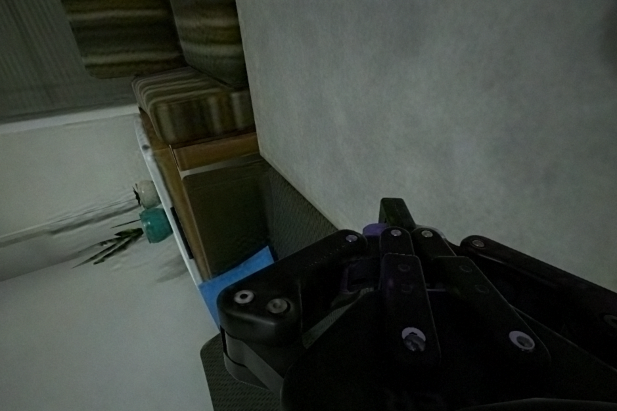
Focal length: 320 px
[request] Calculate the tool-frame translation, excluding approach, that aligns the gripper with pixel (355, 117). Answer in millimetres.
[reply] Go 6 mm left and 16 mm up.
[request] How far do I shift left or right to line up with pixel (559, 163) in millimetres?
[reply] 110 mm right, approximately.
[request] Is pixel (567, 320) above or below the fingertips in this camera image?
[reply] Pixel (567, 320) appears below the fingertips in the camera image.
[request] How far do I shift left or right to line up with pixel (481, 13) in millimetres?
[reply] 67 mm right, approximately.
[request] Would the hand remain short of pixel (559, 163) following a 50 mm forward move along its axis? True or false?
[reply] false
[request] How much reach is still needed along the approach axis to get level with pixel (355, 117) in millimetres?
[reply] Around 222 mm to go.
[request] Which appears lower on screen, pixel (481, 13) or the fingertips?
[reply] In the image, the fingertips appear lower than pixel (481, 13).
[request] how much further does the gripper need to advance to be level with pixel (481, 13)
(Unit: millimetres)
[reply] 89 mm along the approach axis.
